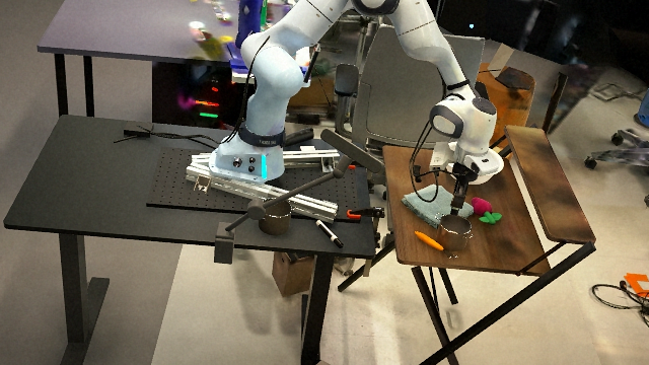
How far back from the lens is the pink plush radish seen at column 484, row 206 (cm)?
237 centimetres
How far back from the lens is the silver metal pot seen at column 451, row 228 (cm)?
228 centimetres
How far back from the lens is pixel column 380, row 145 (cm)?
329 centimetres
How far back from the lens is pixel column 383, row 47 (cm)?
292 centimetres
